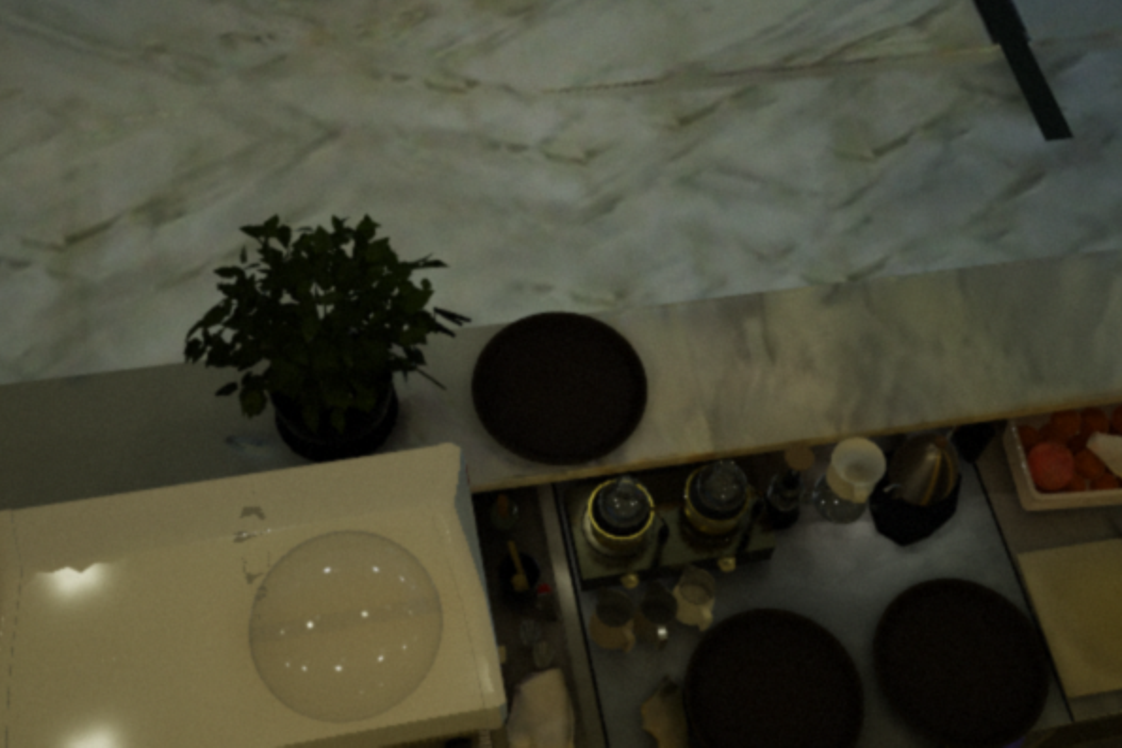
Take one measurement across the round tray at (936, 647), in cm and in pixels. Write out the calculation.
True size ≈ 34.8 cm
Edges: (873, 663), (1047, 663)
Size in the image = 1047 - 873 = 174 px
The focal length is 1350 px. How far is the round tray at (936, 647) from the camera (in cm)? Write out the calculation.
Distance = focal length × true size / size in the image = 1350 × 34.8 / 174 = 270.0 cm
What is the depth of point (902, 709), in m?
2.59
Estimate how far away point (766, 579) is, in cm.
273.2
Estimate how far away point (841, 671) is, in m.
2.63
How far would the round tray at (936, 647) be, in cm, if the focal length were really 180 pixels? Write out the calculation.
Distance = focal length × true size / size in the image = 180 × 34.8 / 174 = 36.0 cm
